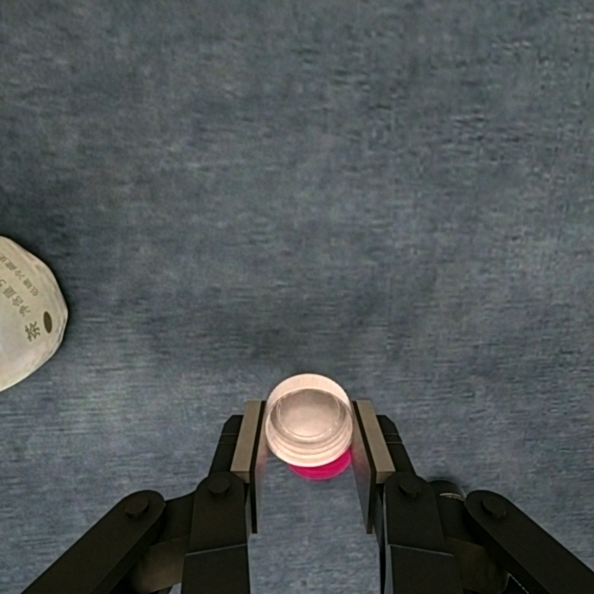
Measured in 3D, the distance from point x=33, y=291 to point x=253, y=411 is 9.9 cm.
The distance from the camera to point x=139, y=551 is 8.0 cm.
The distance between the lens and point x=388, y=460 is 10.3 cm.
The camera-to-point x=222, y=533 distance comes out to 8.1 cm.
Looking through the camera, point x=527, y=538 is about 8.0 cm away.
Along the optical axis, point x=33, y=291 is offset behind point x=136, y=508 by 6.0 cm.
